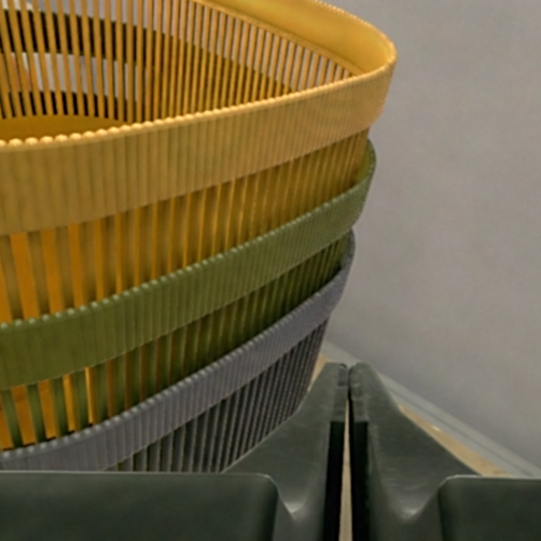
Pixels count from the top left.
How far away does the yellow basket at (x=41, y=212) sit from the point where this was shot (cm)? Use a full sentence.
The yellow basket at (x=41, y=212) is at a depth of 14.0 centimeters.
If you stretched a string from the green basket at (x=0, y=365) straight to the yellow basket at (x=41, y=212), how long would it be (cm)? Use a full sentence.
Measured point to point, the green basket at (x=0, y=365) and the yellow basket at (x=41, y=212) are 4.3 centimeters apart.
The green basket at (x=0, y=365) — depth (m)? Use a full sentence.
The green basket at (x=0, y=365) is at a depth of 0.157 meters.
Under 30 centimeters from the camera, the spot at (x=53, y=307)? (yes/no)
No.
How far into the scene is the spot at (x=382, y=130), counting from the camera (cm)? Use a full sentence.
Seen from the camera, the spot at (x=382, y=130) lies at a depth of 55.3 centimeters.
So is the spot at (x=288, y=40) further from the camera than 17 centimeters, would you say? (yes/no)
Yes.
